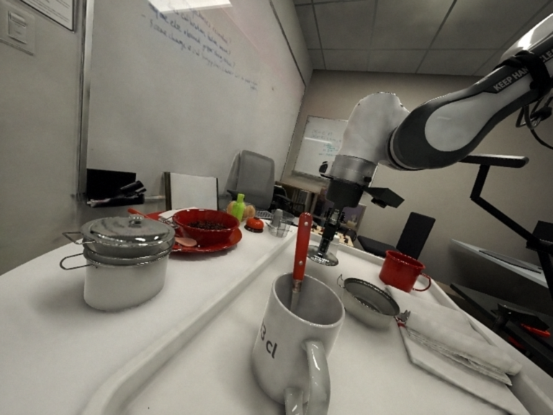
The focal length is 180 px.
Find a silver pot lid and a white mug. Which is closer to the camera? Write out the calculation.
Silver pot lid: pixel (322, 260), depth: about 39.8 cm
White mug: pixel (289, 357), depth: about 16.2 cm
Depths: 16.2 < 39.8
Answer: white mug
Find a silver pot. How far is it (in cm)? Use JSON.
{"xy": [383, 308], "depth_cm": 35.3}
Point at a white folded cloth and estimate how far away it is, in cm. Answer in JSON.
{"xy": [455, 347], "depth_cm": 28.2}
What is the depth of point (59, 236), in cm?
82.2
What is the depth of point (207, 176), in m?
1.51
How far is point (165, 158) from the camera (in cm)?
113.9
